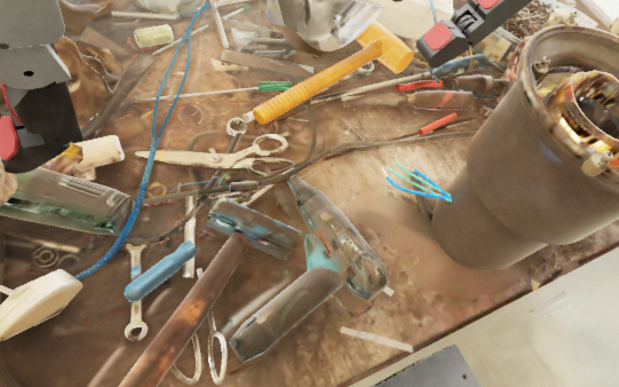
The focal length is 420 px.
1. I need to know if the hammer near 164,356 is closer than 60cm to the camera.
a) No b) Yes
b
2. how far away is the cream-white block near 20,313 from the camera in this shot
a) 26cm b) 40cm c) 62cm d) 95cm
b
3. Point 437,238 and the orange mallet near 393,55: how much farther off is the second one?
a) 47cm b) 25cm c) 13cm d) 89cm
c
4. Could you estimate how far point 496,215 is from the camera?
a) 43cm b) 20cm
a
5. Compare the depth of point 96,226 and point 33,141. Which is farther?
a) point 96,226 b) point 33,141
a
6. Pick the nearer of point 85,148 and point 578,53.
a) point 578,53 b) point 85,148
a
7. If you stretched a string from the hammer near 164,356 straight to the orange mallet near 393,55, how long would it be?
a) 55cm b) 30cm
a
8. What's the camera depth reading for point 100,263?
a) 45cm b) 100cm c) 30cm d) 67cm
a
